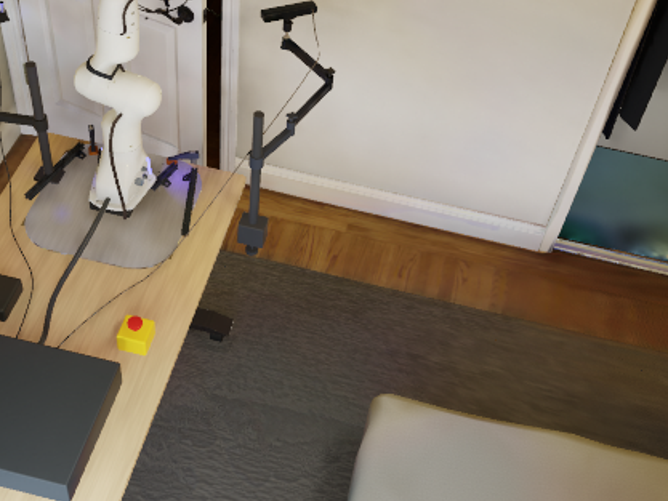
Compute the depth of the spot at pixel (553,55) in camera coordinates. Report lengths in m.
3.27 m

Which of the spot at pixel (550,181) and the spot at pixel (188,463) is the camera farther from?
the spot at pixel (550,181)

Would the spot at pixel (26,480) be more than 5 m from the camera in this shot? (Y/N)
N

